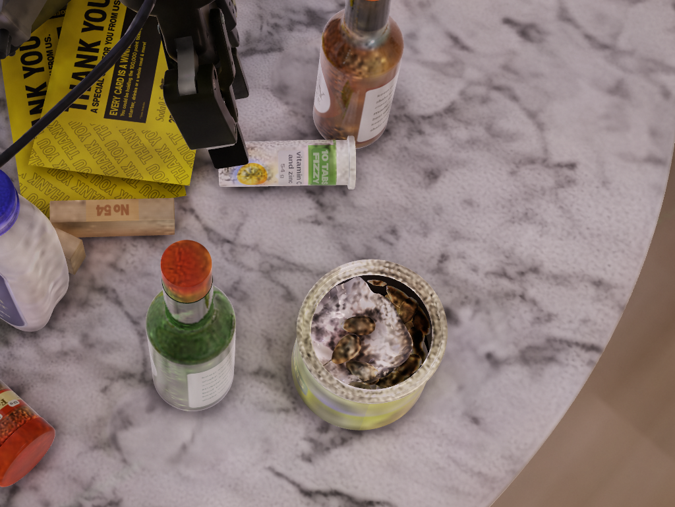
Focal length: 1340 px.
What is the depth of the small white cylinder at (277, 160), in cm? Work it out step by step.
Real size ≈ 2.9 cm
Edges: (277, 140), (278, 186)
Size in pixels = sqrt((278 - 277)^2 + (186 - 140)^2) = 46 px
Depth = focal length * real size / size in pixels = 1340 * 2.9 / 46 = 84.5 cm
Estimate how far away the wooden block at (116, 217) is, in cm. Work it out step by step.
Real size ≈ 7.5 cm
Edges: (50, 219), (174, 216)
Size in pixels = sqrt((174 - 50)^2 + (219 - 216)^2) = 124 px
Depth = focal length * real size / size in pixels = 1340 * 7.5 / 124 = 81.0 cm
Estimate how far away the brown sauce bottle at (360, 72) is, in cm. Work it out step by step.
Real size ≈ 4.9 cm
Edges: (318, 67), (397, 77)
Size in pixels = sqrt((397 - 318)^2 + (77 - 67)^2) = 80 px
Depth = focal length * real size / size in pixels = 1340 * 4.9 / 80 = 82.1 cm
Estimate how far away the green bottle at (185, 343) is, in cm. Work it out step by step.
Real size ≈ 4.7 cm
Edges: (148, 345), (235, 342)
Size in pixels = sqrt((235 - 148)^2 + (345 - 342)^2) = 87 px
Depth = focal length * real size / size in pixels = 1340 * 4.7 / 87 = 72.4 cm
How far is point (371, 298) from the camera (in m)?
0.794
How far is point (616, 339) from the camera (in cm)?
165.0
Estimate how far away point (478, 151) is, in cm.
88.9
